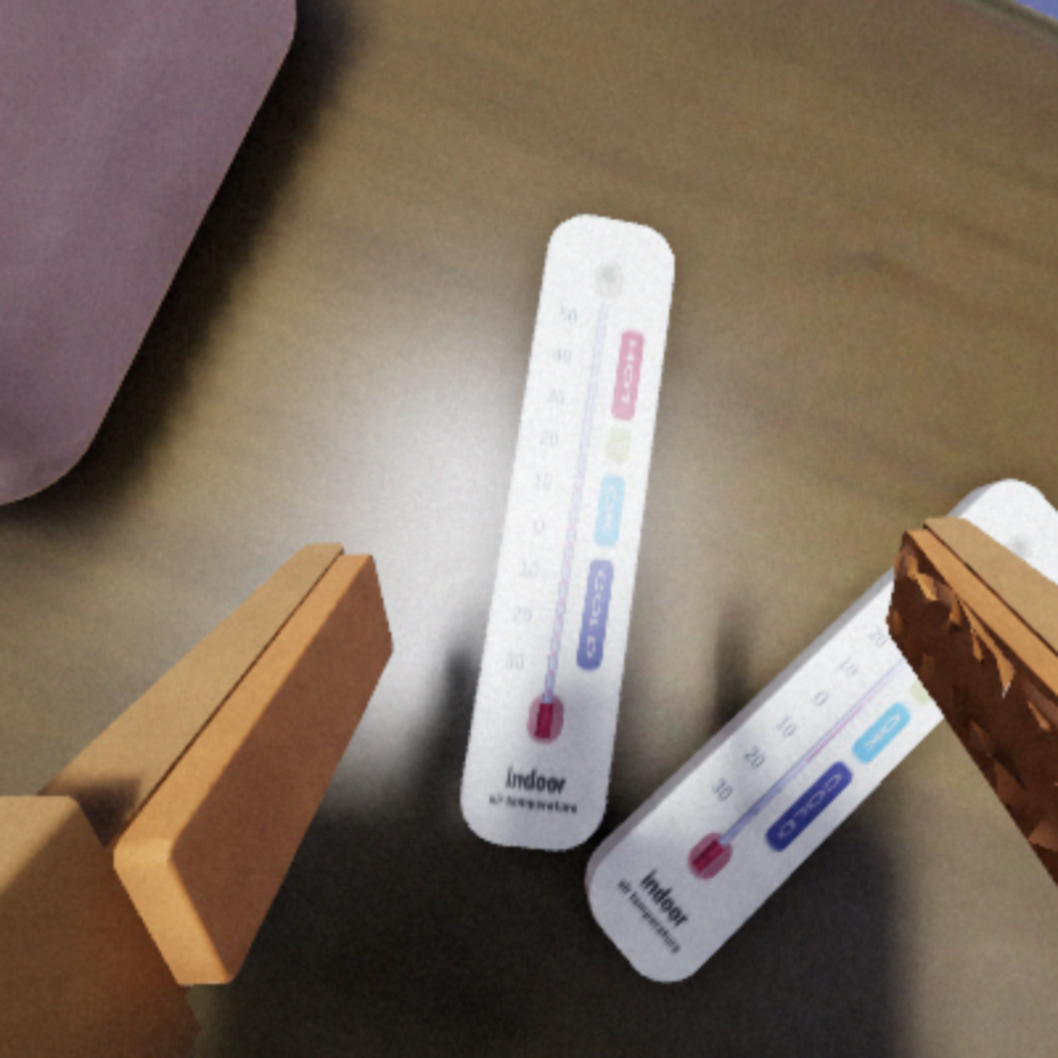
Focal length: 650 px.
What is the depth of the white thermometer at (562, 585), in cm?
14.6
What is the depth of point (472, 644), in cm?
14.9
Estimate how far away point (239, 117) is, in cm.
14.8
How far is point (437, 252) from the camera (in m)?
0.16
